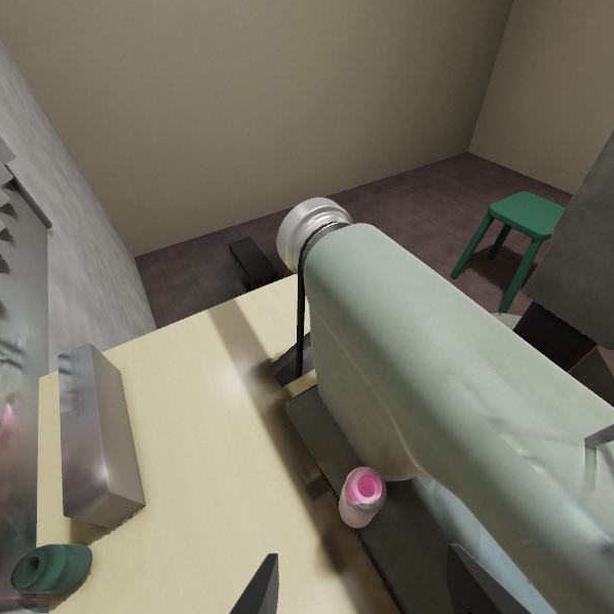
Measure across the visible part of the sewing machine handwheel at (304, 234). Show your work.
Actual span ≈ 7.6 cm
Opposite edges: (281, 258), (336, 203)
Span in pixels = √((336 - 281)² + (258 - 203)²) = 78 px
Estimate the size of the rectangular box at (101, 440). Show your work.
Actual span ≈ 19.1 cm
Opposite edges: (99, 351), (104, 526)
Span in pixels = √((104 - 99)² + (526 - 351)²) = 175 px
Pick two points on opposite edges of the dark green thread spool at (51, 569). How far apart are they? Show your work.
Actual span ≈ 3.9 cm
Opposite edges: (51, 544), (51, 593)
Span in pixels = 593 - 544 = 49 px
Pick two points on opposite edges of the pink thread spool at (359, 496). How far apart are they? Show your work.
Actual span ≈ 3.2 cm
Opposite edges: (342, 489), (381, 506)
Span in pixels = √((381 - 342)² + (506 - 489)²) = 43 px
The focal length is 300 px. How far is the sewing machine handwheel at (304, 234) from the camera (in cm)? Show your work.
Depth = focal length · actual span / span in pixels = 300 · 7.6 / 78 = 29.2 cm
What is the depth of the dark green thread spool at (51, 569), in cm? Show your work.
Depth = focal length · actual span / span in pixels = 300 · 3.9 / 49 = 23.9 cm
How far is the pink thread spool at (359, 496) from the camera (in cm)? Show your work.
Depth = focal length · actual span / span in pixels = 300 · 3.2 / 43 = 22.3 cm
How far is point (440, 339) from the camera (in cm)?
18.1
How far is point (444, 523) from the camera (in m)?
0.304
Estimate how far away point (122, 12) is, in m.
1.283
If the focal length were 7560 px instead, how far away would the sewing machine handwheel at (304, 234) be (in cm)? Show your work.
Depth = focal length · actual span / span in pixels = 7560 · 7.6 / 78 = 736.6 cm
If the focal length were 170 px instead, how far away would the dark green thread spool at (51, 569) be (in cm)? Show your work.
Depth = focal length · actual span / span in pixels = 170 · 3.9 / 49 = 13.5 cm
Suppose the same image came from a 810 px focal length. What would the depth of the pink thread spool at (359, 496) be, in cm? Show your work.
Depth = focal length · actual span / span in pixels = 810 · 3.2 / 43 = 60.3 cm
